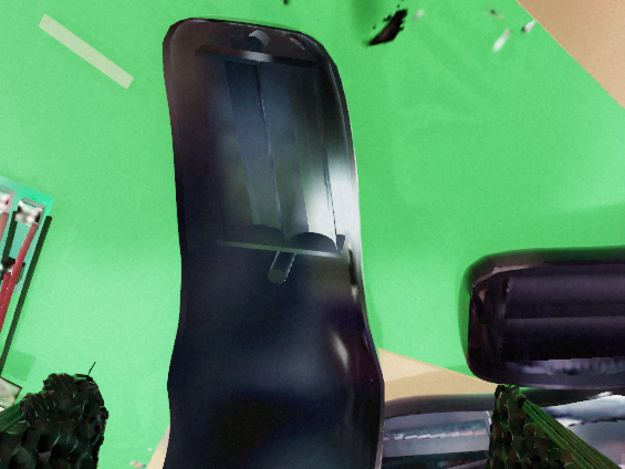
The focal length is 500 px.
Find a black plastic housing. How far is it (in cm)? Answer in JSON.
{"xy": [274, 412], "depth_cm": 17.2}
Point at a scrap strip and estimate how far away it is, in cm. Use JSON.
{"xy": [99, 62], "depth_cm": 12.8}
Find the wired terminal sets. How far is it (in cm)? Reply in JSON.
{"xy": [8, 226], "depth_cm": 14.7}
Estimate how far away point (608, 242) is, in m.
0.166
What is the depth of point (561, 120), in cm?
14.4
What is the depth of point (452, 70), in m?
0.135
